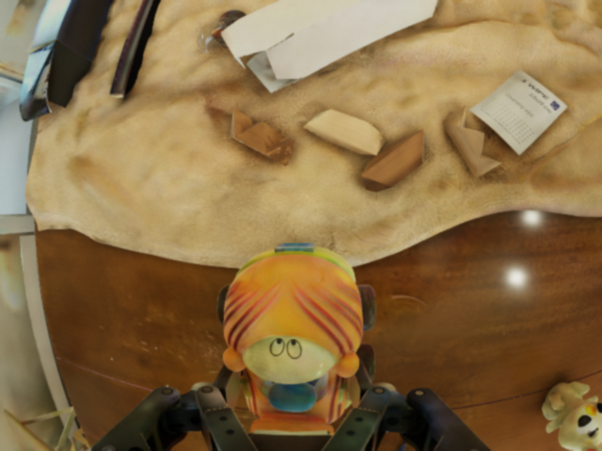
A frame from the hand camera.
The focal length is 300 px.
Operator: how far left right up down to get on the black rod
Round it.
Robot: left by 7 inches, then up by 10 inches
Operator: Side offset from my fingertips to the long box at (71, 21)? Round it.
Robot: left by 10 inches
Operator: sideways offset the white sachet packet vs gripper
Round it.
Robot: right by 7 inches
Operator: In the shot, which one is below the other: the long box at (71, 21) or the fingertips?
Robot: the fingertips
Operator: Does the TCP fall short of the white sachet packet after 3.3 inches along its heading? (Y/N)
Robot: N
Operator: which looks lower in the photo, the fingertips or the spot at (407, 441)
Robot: the spot at (407, 441)
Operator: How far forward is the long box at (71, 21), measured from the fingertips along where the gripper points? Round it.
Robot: 2 inches
